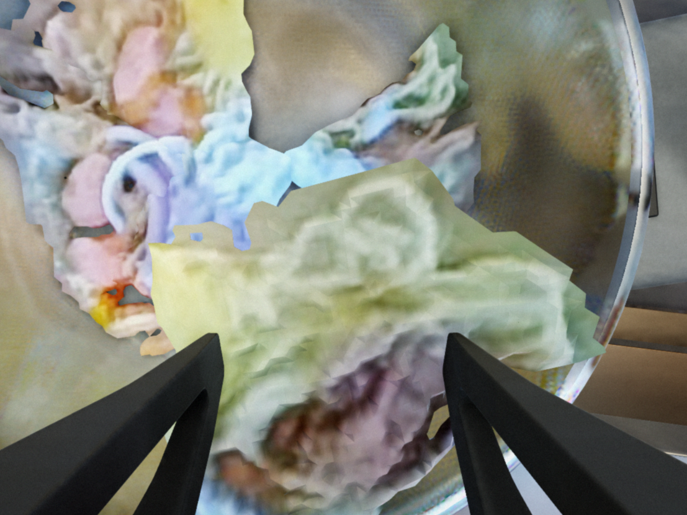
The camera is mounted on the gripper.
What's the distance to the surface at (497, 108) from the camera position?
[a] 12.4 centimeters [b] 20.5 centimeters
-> b
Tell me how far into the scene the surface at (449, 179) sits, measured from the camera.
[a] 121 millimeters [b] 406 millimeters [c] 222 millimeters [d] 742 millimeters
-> c
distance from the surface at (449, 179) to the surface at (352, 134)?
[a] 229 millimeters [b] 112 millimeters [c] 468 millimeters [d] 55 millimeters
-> d
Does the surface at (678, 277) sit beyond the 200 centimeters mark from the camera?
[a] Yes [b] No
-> b
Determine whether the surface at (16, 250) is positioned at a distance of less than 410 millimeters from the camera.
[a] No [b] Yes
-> b
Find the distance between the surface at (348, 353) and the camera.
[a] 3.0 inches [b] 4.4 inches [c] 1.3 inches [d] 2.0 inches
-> b
